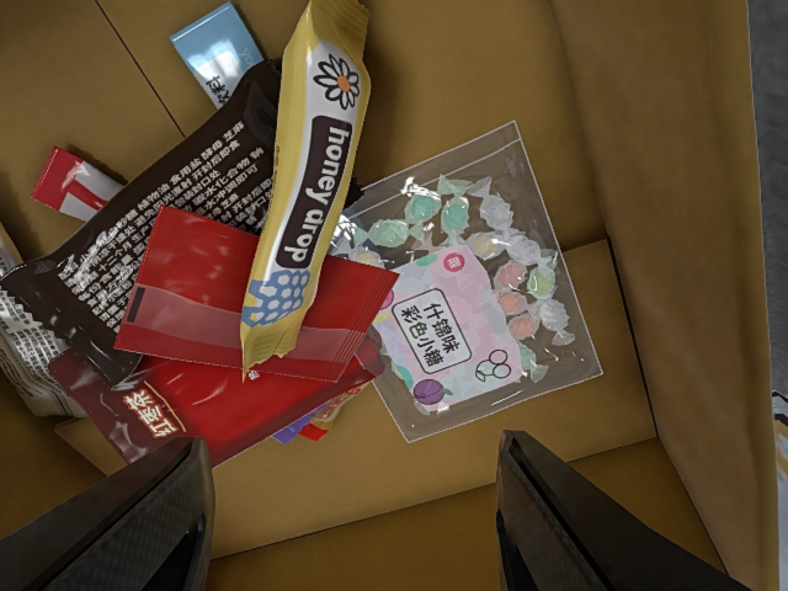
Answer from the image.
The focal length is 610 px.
the yellow candy pack at (324, 54) along-axis distance ahead of gripper:
10 centimetres
the red stick sachet at (75, 198) horizontal side vs hand:
left
the light blue stick sachet at (228, 48) side relative to gripper (left/right):
left
hand lateral shift for point (104, 345):
left: 9 centimetres
claw alignment to the yellow candy pack at (324, 54):
left: 1 centimetre; up: 6 centimetres
Image up/down needed from the gripper axis for the light blue stick sachet at (228, 48):
up
the light blue stick sachet at (228, 48) forward distance from tips along the gripper's axis:
13 centimetres
